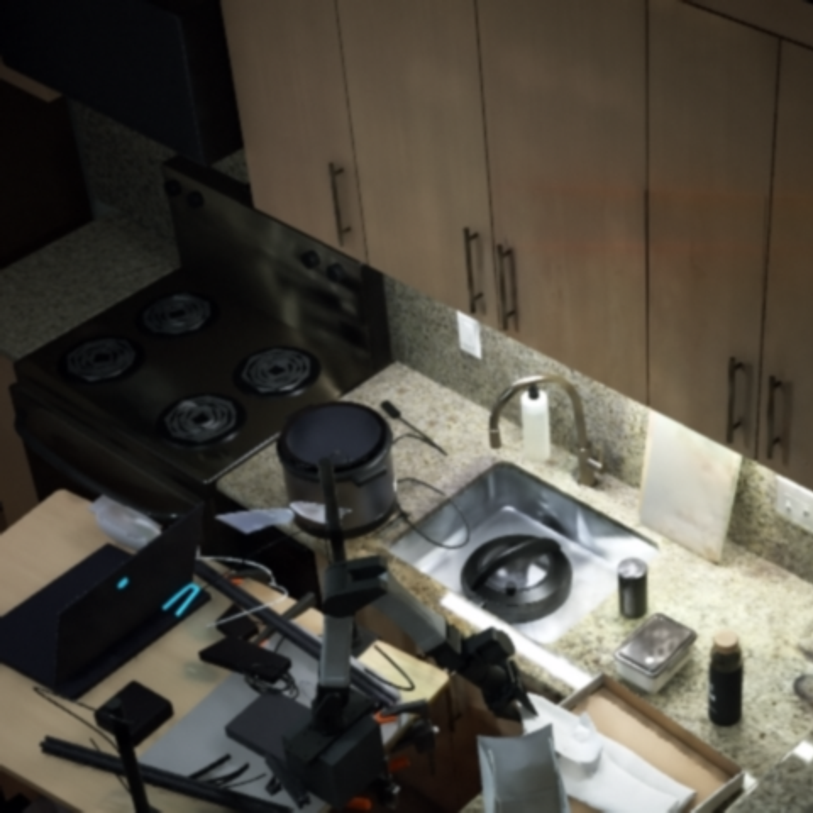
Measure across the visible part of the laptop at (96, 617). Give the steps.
Physical size ≈ 46.4 cm
Opposite edges: (18, 672), (198, 547)
Size in pixels = √((198 - 18)² + (672 - 547)²) = 219 px
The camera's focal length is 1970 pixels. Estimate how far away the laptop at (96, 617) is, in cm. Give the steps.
Depth = focal length · physical size / size in pixels = 1970 · 46.4 / 219 = 417.4 cm
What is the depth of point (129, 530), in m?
4.584
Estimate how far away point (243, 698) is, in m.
4.236
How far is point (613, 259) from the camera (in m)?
3.816
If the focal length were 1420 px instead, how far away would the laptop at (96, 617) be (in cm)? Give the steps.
Depth = focal length · physical size / size in pixels = 1420 · 46.4 / 219 = 300.9 cm
